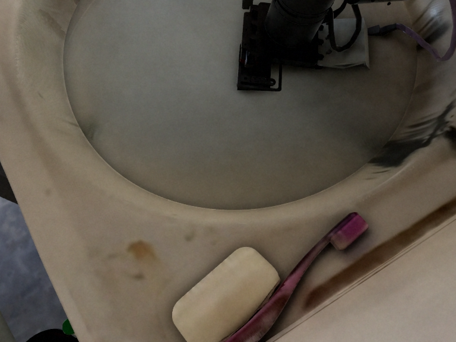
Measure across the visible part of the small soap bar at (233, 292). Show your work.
Physical span ≈ 8.1 cm
Edges: (183, 336), (268, 262)
Apparent span = √((268 - 183)² + (336 - 262)²) = 113 px
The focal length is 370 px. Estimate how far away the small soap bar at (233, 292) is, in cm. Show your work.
Depth = focal length × physical span / apparent span = 370 × 8.1 / 113 = 26.5 cm
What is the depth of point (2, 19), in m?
0.40
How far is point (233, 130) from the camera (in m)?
0.41
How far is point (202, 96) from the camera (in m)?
0.42
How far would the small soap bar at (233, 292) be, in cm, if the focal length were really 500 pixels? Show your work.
Depth = focal length × physical span / apparent span = 500 × 8.1 / 113 = 35.8 cm
